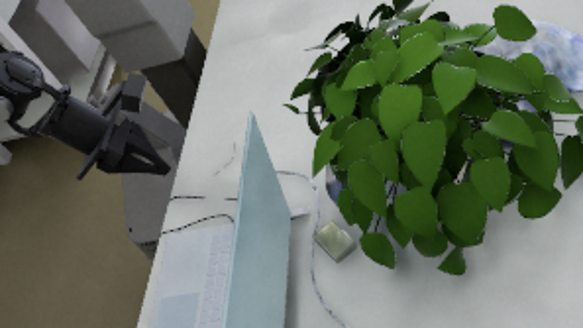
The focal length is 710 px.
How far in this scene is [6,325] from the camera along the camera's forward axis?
2.390m

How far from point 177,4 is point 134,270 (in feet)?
3.442

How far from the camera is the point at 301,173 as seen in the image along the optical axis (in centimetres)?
125.0

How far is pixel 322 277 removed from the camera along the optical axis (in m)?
1.107

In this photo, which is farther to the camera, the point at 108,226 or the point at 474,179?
the point at 108,226

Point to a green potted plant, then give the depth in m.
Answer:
[397, 130], 0.895 m

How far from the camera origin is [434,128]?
0.849 m

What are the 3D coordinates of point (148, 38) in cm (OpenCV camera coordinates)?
(-31.1, -27.2, 151.7)

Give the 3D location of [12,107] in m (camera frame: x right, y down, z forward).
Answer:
(-0.324, -0.066, 0.813)

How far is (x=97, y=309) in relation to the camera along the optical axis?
89.51 inches

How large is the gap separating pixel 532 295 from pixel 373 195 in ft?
0.851

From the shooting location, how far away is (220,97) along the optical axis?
1478 mm

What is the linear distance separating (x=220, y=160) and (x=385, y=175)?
0.534 meters

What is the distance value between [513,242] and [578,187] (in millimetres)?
125

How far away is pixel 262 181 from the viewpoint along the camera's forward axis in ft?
3.324

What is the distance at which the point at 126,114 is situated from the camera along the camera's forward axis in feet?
5.910

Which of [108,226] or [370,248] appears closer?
[370,248]
